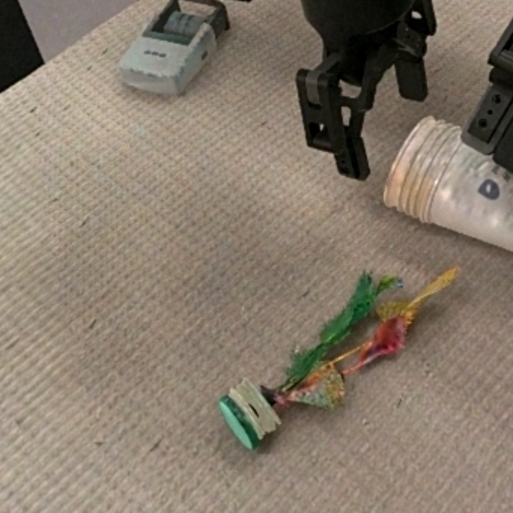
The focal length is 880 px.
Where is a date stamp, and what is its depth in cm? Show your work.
Pixel: (184, 48)
Endpoints: (146, 23), (204, 63)
Size in the image = √((204 - 146)² + (63 - 23)²) = 70 px
True size ≈ 6.7 cm
Depth = focal length · true size / size in the image = 880 · 6.7 / 70 = 84.2 cm
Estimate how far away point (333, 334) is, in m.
0.597
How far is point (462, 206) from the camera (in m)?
0.621
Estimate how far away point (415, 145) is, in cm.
63.0
